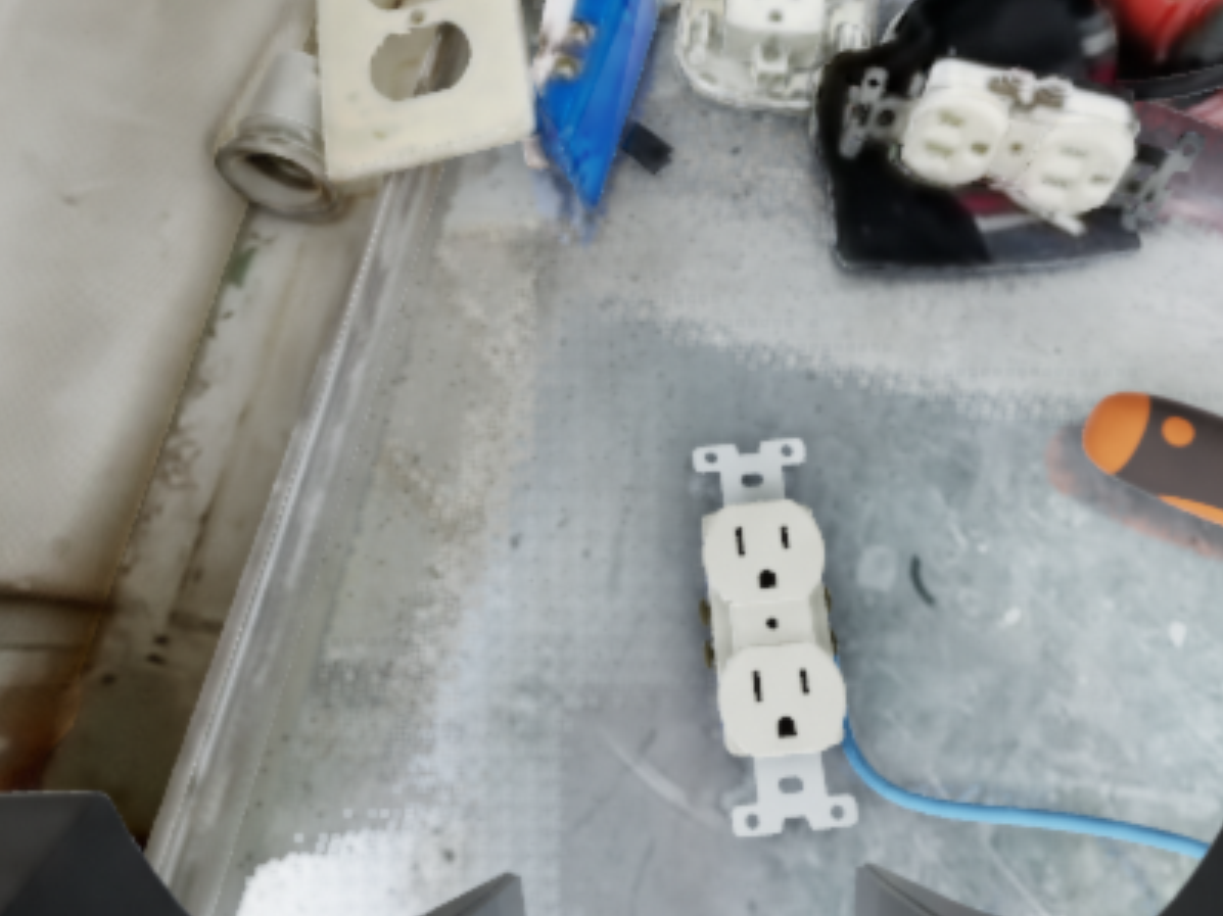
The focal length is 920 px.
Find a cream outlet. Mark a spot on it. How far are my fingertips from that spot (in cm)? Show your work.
Where the fingertips would meet: pixel (689, 890), depth ~ 14.9 cm
Cream outlet: pixel (1055, 163), depth ~ 29.6 cm
Forward = object depth - fingertip depth = 29.6 - 14.9 = 14.7 cm
Right of the fingertips ~ 12.1 cm
Down from the fingertips ~ -15.4 cm
Distance = sqrt(forward**2 + right**2 + down**2) = sqrt(14.7**2 + 12.1**2 + (-15.4)**2) = 24.5 cm
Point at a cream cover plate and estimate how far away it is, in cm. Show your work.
Position in the image: (476, 105)
Edge pixels: (319, 41), (521, 7)
Size in the image = sqrt((521 - 319)**2 + (41 - 7)**2) = 205 px
Physical size ~ 7.1 cm
Depth = focal length * physical size / size in the image = 920 * 7.1 / 205 = 31.9 cm
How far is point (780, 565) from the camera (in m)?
0.257
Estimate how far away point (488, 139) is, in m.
0.294
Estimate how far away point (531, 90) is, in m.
0.299
